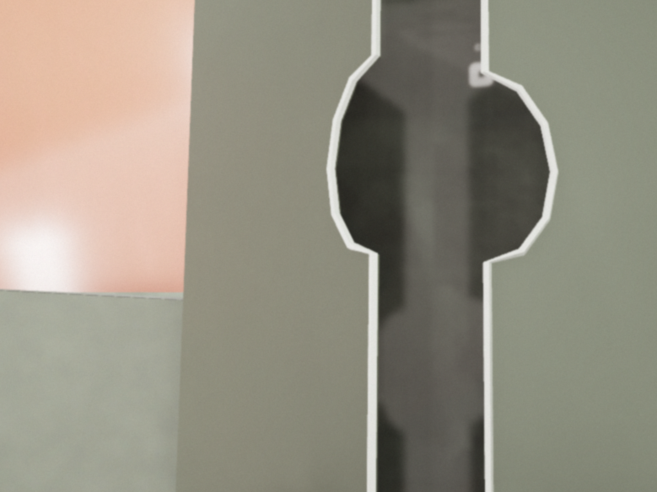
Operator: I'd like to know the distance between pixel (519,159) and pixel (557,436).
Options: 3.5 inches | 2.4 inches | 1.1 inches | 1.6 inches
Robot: 3.5 inches
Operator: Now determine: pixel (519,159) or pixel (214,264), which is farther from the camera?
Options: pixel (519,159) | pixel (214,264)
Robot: pixel (519,159)
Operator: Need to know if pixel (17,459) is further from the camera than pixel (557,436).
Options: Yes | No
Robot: Yes
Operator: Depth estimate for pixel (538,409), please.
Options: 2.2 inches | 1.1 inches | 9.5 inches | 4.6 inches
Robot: 4.6 inches
